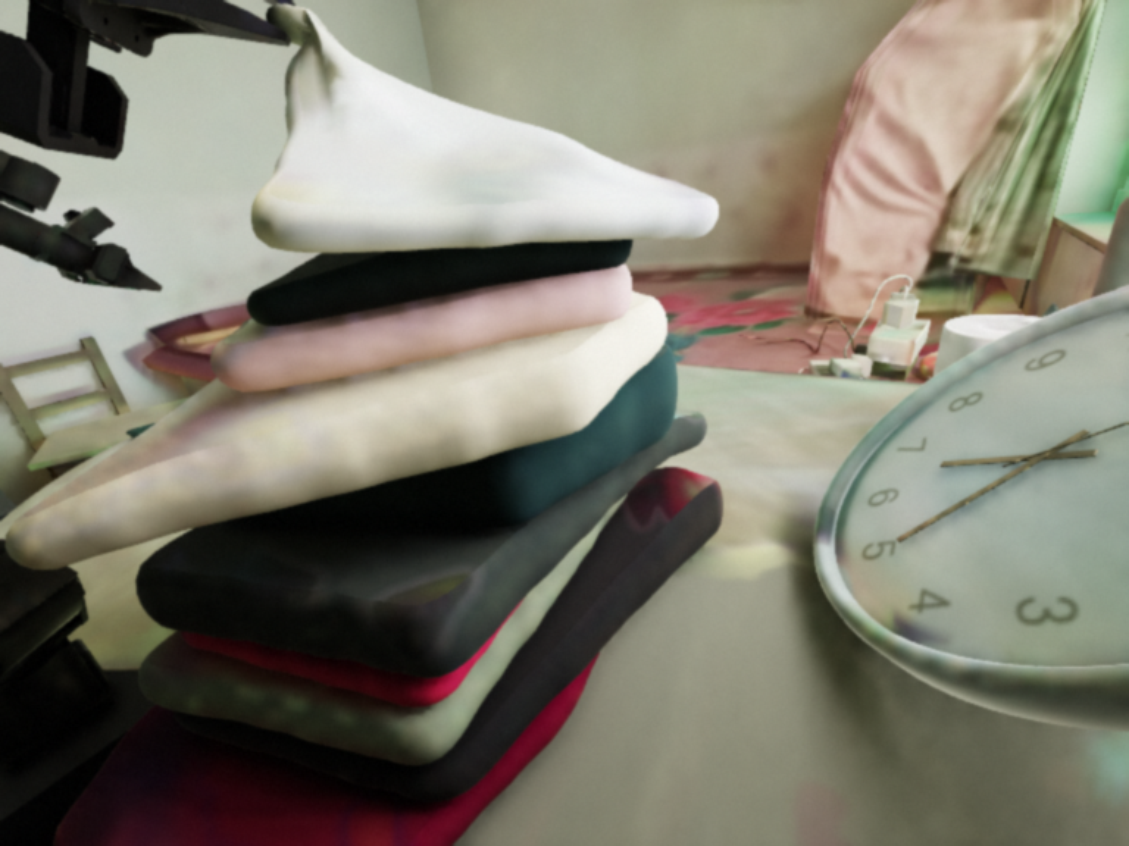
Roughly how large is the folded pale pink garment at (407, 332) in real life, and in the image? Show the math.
Real span ≈ 19.3 cm
Edge pixels: (210, 361), (631, 300)
Span in pixels = √((631 − 210)² + (361 − 300)²) = 425 px
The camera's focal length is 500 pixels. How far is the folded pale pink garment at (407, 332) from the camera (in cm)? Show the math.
Distance from the camera = focal length × real span ÷ span in pixels = 500 × 19.3 ÷ 425 = 22.7 cm
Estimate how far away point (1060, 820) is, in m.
0.233
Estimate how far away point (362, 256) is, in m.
0.246
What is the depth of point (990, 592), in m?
0.266
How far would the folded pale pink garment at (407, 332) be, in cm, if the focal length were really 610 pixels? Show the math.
Distance from the camera = focal length × real span ÷ span in pixels = 610 × 19.3 ÷ 425 = 27.7 cm
